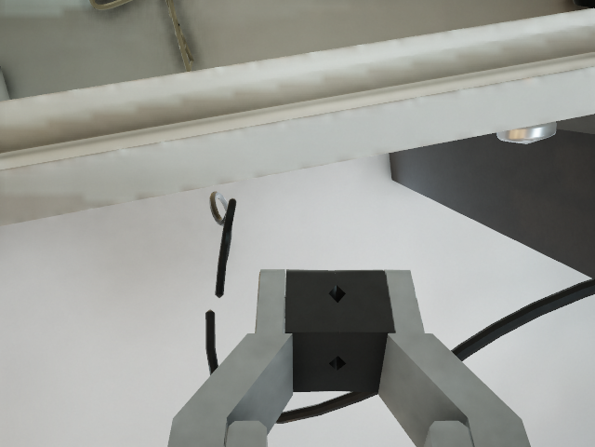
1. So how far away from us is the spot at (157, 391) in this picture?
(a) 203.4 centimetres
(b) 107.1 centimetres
b
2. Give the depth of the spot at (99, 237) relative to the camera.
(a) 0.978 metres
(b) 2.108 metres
a
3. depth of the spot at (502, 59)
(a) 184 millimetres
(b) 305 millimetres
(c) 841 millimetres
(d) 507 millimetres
a
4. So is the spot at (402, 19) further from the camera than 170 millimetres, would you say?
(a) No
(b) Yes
b
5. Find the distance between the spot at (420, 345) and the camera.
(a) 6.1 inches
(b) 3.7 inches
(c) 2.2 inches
b
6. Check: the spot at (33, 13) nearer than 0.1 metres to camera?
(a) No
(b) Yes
a
